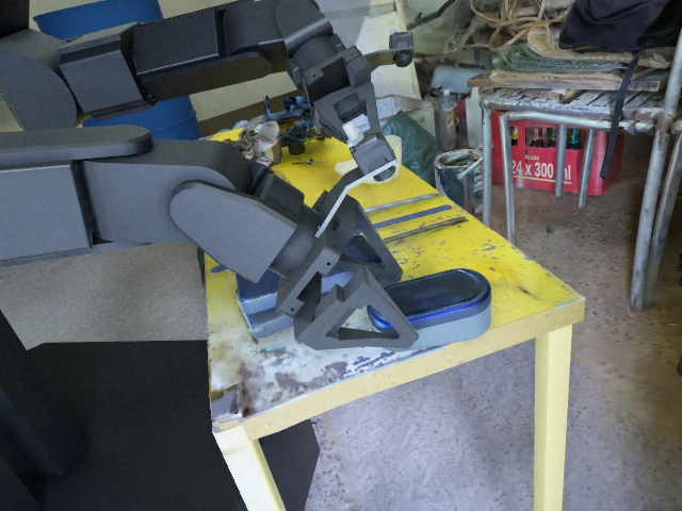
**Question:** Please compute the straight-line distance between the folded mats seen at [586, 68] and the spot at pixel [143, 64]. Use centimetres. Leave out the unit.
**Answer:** 86.2

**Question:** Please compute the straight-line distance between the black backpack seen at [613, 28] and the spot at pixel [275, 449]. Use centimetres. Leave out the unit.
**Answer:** 97.9

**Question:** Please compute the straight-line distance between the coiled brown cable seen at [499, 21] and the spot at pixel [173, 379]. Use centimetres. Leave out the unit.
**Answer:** 176.6

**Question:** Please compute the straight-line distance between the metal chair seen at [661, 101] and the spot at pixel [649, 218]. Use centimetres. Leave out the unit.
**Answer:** 22.6

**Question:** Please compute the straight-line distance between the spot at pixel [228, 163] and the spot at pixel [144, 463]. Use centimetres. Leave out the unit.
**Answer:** 49.9

